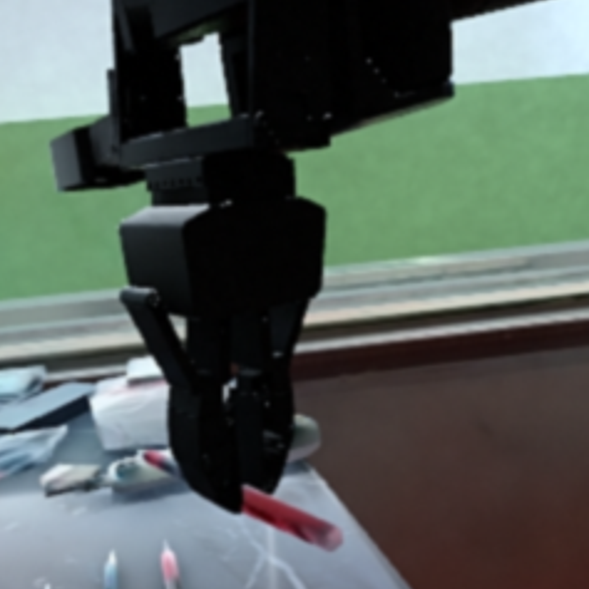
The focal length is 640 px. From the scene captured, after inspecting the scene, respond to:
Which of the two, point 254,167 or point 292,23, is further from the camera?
point 254,167

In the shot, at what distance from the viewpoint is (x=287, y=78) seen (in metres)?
0.26

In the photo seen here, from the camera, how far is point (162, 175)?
28.4cm

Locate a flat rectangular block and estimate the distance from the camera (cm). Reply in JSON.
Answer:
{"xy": [38, 411], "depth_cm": 59.0}

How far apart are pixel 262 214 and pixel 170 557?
0.656ft

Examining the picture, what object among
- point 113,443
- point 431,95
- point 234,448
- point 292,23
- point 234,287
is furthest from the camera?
point 113,443

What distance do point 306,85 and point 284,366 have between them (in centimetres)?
12.8

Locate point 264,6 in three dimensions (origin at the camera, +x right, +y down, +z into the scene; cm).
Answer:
(-1.4, -9.8, 24.6)

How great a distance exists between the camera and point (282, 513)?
0.29 meters

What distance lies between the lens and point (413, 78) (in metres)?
0.32

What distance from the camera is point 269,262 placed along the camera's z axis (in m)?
0.29

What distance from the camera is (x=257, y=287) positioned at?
11.30 inches

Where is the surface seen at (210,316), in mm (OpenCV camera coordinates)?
(-37, 10, 270)

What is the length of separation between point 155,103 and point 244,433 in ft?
0.56

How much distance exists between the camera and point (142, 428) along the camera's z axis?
0.53 metres

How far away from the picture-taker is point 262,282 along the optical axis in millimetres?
289

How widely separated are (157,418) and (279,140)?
13.58 inches

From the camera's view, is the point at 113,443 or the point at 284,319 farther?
the point at 113,443
